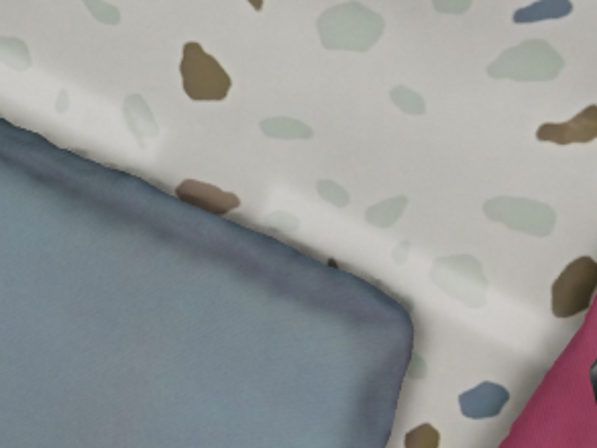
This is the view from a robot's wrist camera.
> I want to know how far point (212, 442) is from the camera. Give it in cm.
29.0 centimeters.
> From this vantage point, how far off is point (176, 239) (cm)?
27.8 centimeters.
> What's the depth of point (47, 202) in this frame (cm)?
28.4 centimeters.
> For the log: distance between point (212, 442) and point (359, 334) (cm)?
6.3 centimeters.
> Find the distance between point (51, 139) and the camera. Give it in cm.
28.7 centimeters.
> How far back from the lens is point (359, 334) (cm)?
27.2 centimeters.
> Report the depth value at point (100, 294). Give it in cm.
28.7 centimeters.
